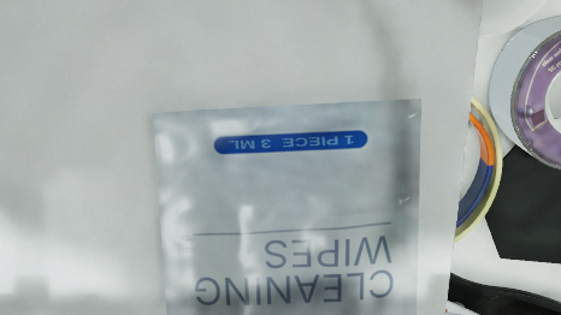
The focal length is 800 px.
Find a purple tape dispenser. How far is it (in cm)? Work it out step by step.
Position in the image: (556, 36)
Opposite edges: (560, 15), (560, 169)
Apparent span = 169 - 15 = 154 px
Actual span ≈ 5.7 cm
Distance from the camera = focal length × actual span / apparent span = 800 × 5.7 / 154 = 29.6 cm
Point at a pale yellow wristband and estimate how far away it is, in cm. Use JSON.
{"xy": [484, 117], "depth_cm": 30.8}
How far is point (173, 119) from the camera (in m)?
0.166
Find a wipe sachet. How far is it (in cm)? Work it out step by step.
Position in the image: (258, 313)
Opposite edges: (163, 270), (417, 257)
Apparent span = √((417 - 163)² + (270 - 257)²) = 254 px
Actual span ≈ 5.7 cm
Distance from the camera = focal length × actual span / apparent span = 800 × 5.7 / 254 = 18.0 cm
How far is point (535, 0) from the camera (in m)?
0.282
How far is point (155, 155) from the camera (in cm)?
16.9
